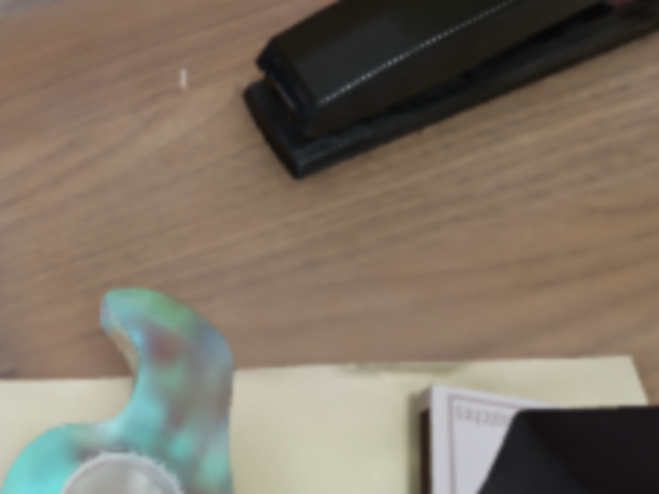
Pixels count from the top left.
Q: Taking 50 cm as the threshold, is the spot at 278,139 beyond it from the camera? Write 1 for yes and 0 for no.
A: 0
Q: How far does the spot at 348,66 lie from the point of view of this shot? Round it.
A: 23 cm.
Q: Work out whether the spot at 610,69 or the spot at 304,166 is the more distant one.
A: The spot at 610,69.
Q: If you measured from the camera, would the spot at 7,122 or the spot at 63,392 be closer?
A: The spot at 63,392.
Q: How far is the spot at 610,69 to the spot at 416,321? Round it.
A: 13 cm.
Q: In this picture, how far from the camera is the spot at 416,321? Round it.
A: 24 cm.
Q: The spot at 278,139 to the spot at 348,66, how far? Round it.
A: 4 cm.
